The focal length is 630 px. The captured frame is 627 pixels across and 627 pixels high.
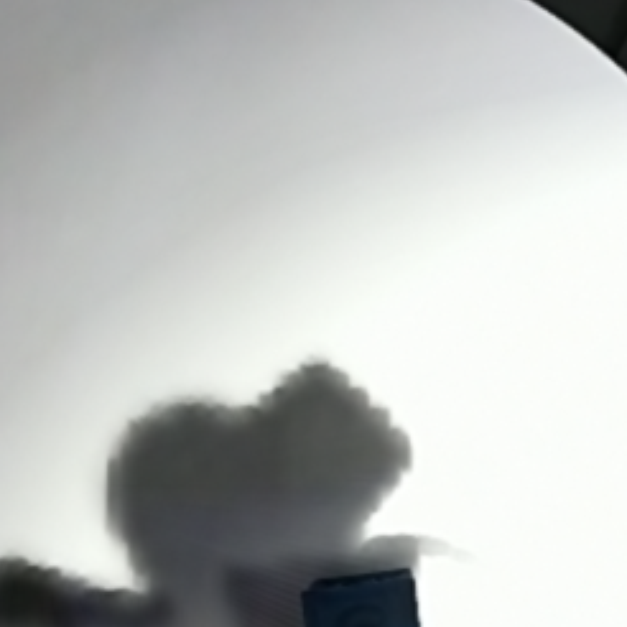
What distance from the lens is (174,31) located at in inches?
18.17

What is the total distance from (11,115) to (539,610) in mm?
519

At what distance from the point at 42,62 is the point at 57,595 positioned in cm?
41.6

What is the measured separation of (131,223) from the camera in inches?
16.16

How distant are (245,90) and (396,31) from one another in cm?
12.0

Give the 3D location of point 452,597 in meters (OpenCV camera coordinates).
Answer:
(0.076, 0.156, 0.315)

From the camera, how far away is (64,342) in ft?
1.280

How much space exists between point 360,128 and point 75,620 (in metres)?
0.367

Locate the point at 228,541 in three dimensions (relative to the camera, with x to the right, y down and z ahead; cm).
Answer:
(-4.9, 12.9, 34.0)

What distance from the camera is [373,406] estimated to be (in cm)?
35.3

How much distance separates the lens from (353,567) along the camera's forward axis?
1.073 ft

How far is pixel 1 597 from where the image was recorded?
34.3 centimetres

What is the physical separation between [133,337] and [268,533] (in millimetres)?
147

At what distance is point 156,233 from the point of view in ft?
1.330

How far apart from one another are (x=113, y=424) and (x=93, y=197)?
0.162m

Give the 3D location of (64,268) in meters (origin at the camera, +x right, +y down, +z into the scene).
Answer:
(-0.170, -0.031, 0.407)

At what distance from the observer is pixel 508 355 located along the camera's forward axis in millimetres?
352

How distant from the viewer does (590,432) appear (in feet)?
1.091
